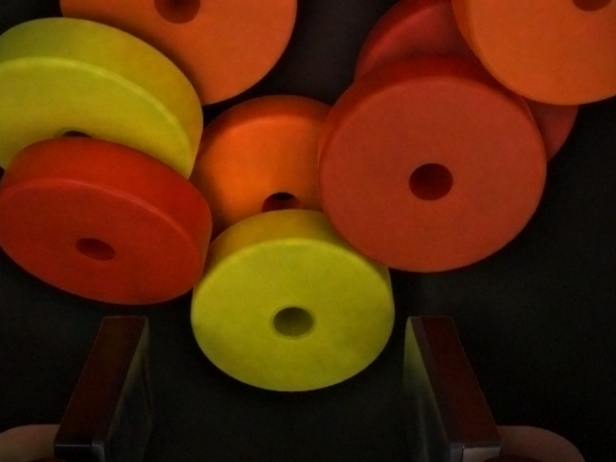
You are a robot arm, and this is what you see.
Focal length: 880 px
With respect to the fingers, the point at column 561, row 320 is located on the right.
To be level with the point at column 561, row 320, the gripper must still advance 8 mm.
